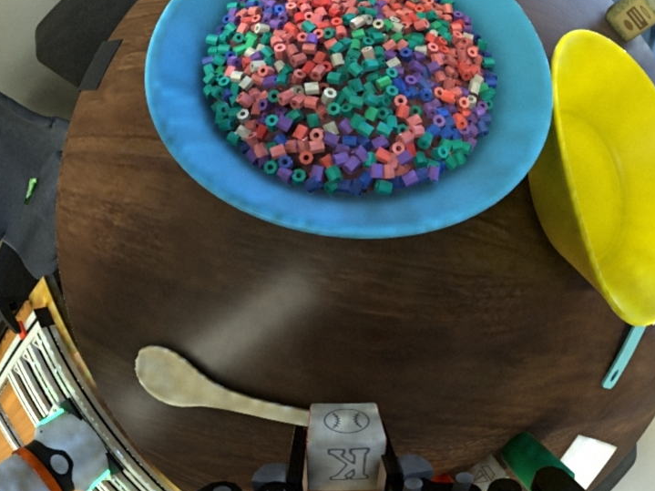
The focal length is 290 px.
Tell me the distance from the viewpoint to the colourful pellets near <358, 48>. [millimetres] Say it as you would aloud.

one hundred seven millimetres

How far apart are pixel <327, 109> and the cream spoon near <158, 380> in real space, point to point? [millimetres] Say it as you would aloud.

one hundred seventy-nine millimetres

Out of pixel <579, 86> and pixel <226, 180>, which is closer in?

pixel <226, 180>

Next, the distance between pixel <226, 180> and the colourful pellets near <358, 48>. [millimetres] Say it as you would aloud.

eighty-two millimetres

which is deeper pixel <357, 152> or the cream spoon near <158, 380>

the cream spoon near <158, 380>

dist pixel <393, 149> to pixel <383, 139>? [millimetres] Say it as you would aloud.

five millimetres

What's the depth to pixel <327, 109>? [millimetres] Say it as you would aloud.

one hundred four millimetres

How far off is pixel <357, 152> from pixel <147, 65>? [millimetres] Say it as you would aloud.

ninety-five millimetres

